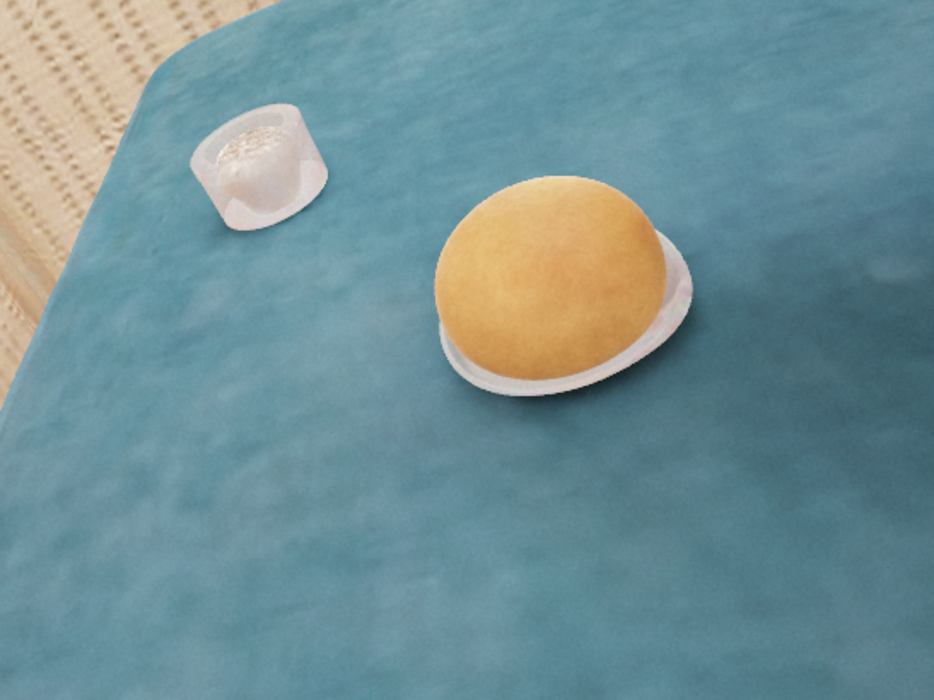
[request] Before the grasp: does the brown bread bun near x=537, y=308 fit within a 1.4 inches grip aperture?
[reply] Nope
